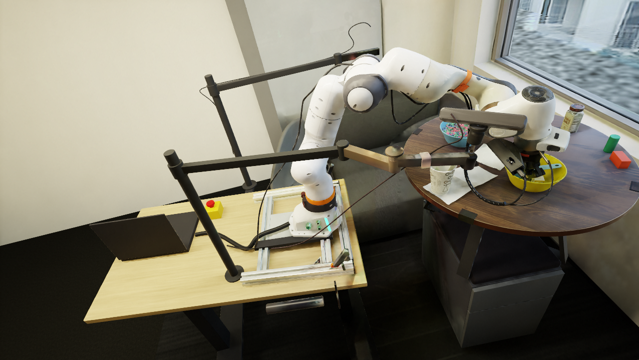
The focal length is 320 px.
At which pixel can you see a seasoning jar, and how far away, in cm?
[573,125], 123.5 cm

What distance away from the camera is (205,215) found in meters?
1.033

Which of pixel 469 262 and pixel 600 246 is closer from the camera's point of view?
pixel 469 262

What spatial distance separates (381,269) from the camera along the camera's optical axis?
2.119 meters

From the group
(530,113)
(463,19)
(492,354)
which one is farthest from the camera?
(463,19)

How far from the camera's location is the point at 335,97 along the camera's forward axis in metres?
0.917

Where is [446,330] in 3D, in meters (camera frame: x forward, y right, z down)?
(1.750, 0.698, 0.824)

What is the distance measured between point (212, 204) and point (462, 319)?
4.231 ft

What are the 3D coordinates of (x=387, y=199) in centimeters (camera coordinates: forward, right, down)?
(207.2, 44.0, 12.8)

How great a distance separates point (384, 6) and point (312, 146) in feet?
5.956

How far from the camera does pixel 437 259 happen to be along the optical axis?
1.704 meters

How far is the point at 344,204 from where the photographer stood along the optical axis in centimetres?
146.4

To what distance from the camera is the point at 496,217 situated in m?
0.996

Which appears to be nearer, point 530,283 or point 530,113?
point 530,113

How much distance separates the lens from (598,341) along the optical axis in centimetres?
158.2

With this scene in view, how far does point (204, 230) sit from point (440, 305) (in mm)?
1389

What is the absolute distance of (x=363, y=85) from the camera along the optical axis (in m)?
0.819

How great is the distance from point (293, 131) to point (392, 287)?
1194mm
